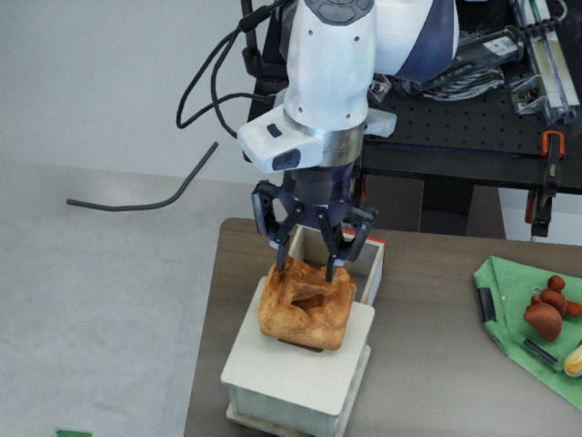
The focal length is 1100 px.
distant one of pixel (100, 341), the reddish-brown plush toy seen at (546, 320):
pixel (100, 341)
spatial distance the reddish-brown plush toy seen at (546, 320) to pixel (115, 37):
1.6 metres
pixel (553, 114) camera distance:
1.5 metres
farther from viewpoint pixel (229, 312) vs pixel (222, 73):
pixel (222, 73)
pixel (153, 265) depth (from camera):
2.4 metres
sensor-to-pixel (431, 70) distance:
1.2 metres
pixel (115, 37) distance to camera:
2.7 metres
